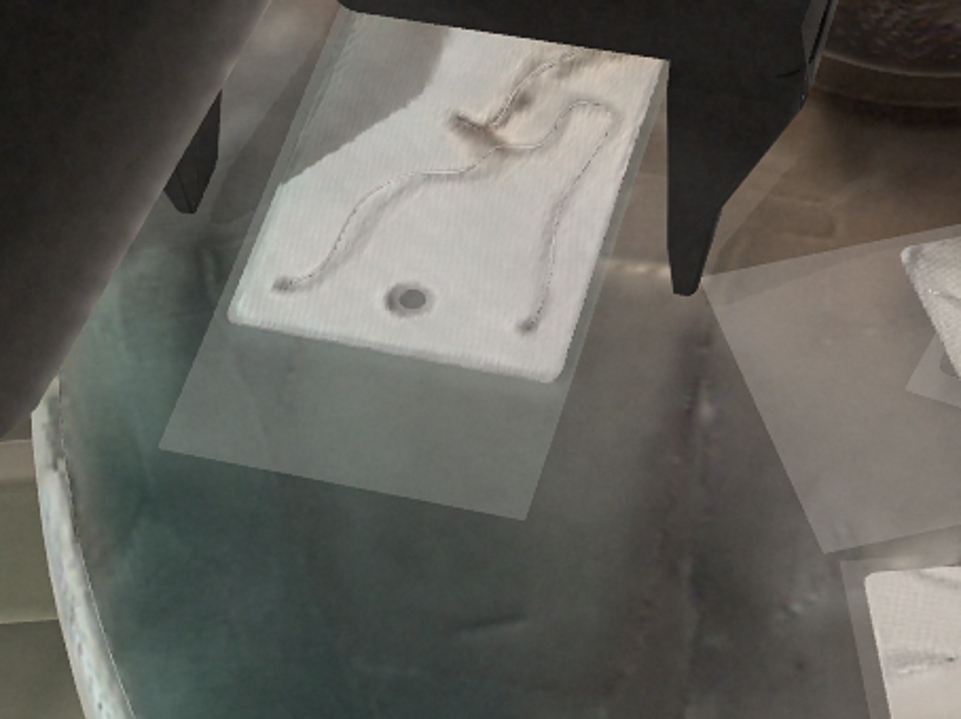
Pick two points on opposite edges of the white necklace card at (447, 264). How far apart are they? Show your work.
Real span ≈ 6.1 cm
Opposite edges: (258, 204), (594, 312)
Apparent span = sqrt((594 - 258)^2 + (312 - 204)^2) = 353 px
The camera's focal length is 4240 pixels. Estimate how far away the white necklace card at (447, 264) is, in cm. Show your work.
Distance from the camera = focal length * real span / apparent span = 4240 * 6.1 / 353 = 73.3 cm
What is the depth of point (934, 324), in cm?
68.1
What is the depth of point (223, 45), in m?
0.267
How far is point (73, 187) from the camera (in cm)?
26.0
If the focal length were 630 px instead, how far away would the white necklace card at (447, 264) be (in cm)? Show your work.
Distance from the camera = focal length * real span / apparent span = 630 * 6.1 / 353 = 10.9 cm
